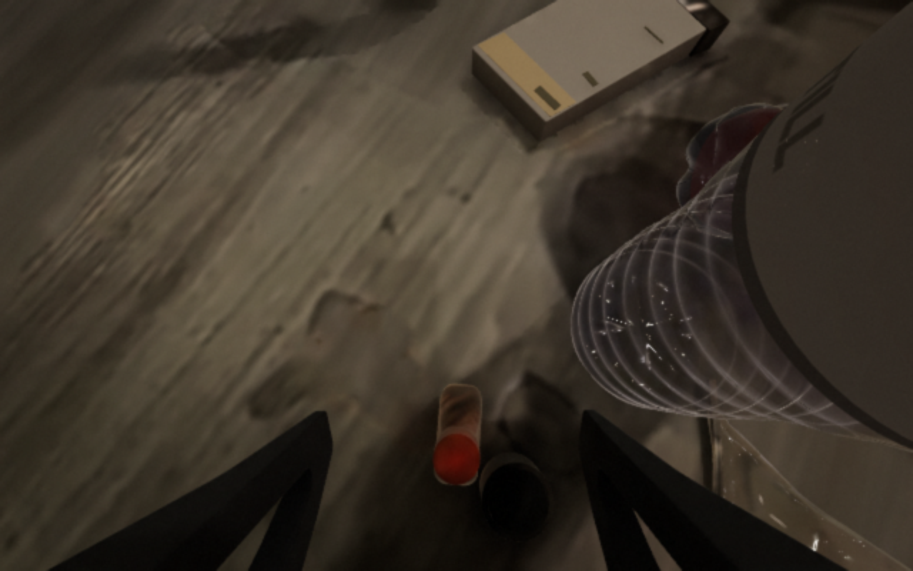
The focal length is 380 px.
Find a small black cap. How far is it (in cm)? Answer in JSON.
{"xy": [512, 510], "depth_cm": 12.9}
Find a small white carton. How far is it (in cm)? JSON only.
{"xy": [644, 36], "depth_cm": 17.4}
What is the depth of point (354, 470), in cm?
14.8
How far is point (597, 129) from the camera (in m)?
0.18
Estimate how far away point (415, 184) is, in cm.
17.6
